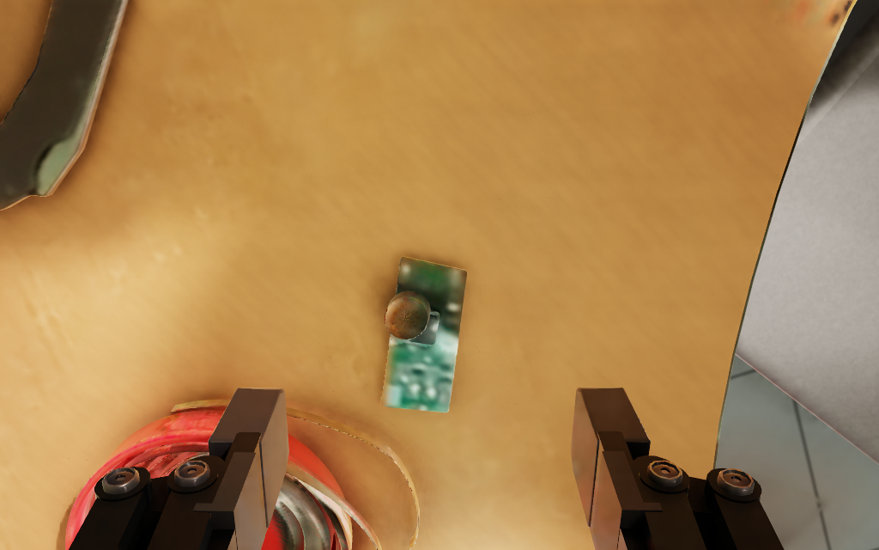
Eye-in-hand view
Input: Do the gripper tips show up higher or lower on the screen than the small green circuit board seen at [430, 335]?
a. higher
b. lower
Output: b
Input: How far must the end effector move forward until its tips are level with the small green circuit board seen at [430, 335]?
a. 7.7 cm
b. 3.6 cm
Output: a
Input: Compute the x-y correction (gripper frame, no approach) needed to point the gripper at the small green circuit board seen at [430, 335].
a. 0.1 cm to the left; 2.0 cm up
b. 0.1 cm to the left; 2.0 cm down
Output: b
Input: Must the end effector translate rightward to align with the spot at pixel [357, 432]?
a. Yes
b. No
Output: b
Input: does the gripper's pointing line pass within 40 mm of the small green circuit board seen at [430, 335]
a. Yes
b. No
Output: a
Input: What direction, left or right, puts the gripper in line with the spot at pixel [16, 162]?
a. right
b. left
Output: b
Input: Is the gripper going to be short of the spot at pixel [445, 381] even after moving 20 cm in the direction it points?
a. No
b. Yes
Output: a
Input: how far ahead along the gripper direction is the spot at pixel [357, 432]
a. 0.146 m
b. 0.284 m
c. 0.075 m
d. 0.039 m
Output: c
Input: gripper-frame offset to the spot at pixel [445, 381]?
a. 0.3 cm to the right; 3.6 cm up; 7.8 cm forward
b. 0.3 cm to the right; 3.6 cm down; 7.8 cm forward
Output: b
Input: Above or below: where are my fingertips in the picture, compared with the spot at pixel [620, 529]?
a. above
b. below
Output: a
